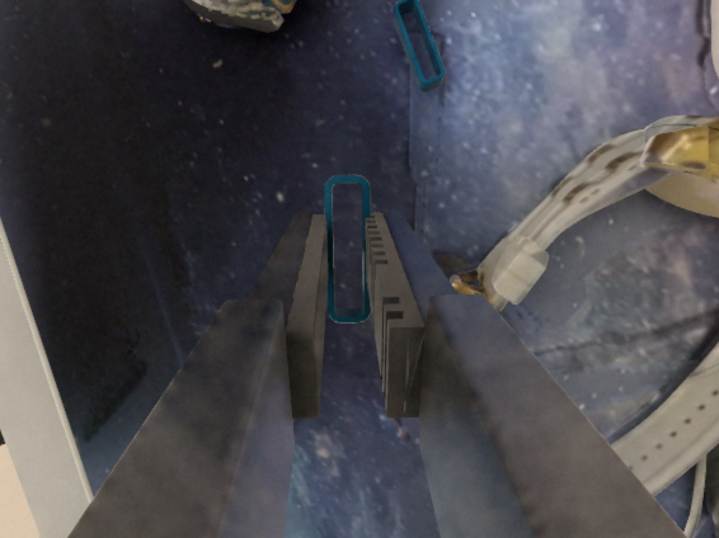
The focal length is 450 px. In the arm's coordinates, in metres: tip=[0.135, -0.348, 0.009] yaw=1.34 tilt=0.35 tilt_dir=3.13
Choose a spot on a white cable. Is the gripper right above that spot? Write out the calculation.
White cable: at (701, 463)
Where the gripper would land: (361, 250)
Error right in the image ≈ 0.127 m
Error up in the image ≈ -0.082 m
Image right, in the arm's axes = (cos(yaw), sin(yaw)) = (cos(1.34), sin(1.34)) = (0.229, 0.973)
Image up, in the arm's axes = (-sin(yaw), cos(yaw)) = (-0.973, 0.229)
Move = error right · image right + error up · image up = 0.127 · (0.229, 0.973) + (-0.082) · (-0.973, 0.229) = (0.109, 0.105) m
New position = tip + move = (0.135, -0.348) + (0.109, 0.105) = (0.244, -0.243) m
Length of the move = √(0.109² + 0.105²) = 0.151 m
Lined up (within 0.02 m)? 0.151 ≥ 0.02, so no
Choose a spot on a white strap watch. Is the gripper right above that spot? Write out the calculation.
White strap watch: at (671, 151)
Where the gripper would land: (361, 250)
Error right in the image ≈ 0.088 m
Error up in the image ≈ 0.025 m
Image right, in the arm's axes = (cos(yaw), sin(yaw)) = (cos(1.34), sin(1.34)) = (0.229, 0.973)
Image up, in the arm's axes = (-sin(yaw), cos(yaw)) = (-0.973, 0.229)
Move = error right · image right + error up · image up = 0.088 · (0.229, 0.973) + 0.025 · (-0.973, 0.229) = (-0.004, 0.091) m
New position = tip + move = (0.135, -0.348) + (-0.004, 0.091) = (0.131, -0.257) m
Length of the move = √((-0.004)² + 0.091²) = 0.091 m
Lined up (within 0.02 m)? 0.091 ≥ 0.02, so no
